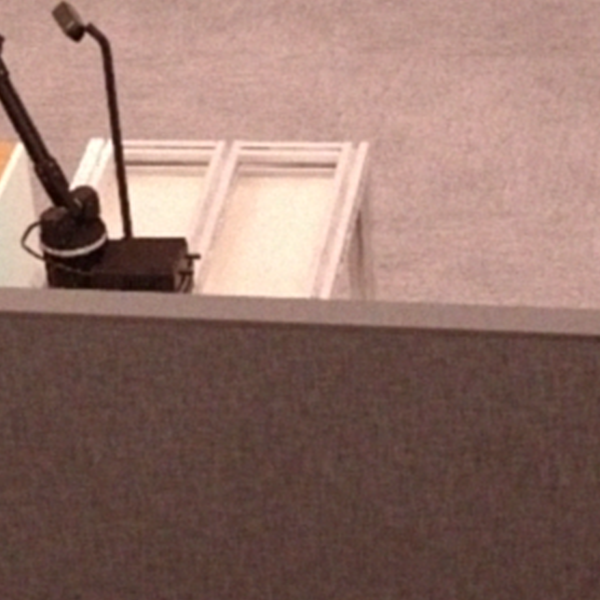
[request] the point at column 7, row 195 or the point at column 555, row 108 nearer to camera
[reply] point at column 7, row 195
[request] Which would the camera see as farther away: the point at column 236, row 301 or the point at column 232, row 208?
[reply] point at column 232, row 208
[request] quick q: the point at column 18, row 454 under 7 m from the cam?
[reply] yep
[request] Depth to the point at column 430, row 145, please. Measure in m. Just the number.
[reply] 5.43
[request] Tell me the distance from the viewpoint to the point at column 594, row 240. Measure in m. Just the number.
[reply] 5.10
